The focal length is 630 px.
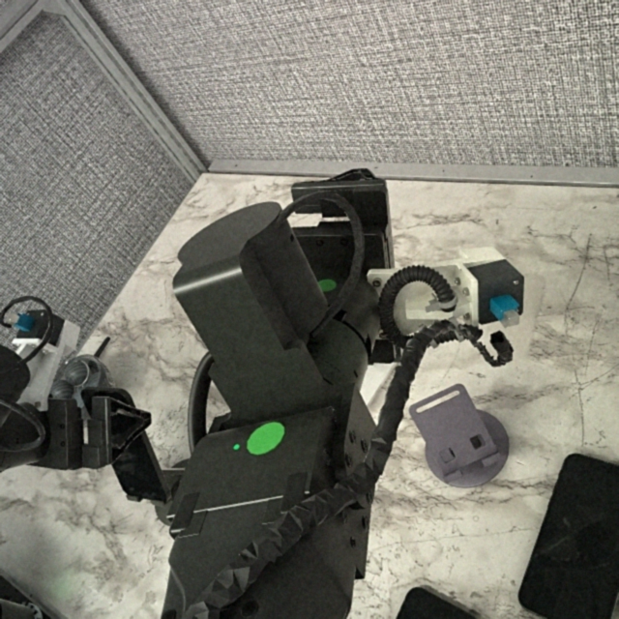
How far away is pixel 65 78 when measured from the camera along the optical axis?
101.1 cm

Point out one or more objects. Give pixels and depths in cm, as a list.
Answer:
- purple round phone stand [456,422]: 57.2 cm

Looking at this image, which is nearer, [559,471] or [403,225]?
[559,471]

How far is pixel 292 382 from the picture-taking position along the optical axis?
0.973ft

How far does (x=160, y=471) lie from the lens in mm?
680

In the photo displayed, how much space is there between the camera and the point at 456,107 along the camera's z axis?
2.711 ft

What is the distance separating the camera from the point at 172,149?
115.2 centimetres

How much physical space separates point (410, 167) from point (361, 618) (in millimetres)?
622

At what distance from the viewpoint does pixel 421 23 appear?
2.455 ft

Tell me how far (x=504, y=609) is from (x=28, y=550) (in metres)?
0.61

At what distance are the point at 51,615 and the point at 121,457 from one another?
0.23m

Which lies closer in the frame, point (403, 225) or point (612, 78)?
point (612, 78)

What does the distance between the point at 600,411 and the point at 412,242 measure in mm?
331

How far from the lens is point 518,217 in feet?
2.55

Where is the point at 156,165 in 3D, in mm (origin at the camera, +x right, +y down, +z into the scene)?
(-288, -270, 1175)

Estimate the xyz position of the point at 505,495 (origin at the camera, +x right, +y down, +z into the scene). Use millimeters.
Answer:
(186, 177, 593)

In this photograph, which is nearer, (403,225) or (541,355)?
(541,355)

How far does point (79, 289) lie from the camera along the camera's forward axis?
1.09m
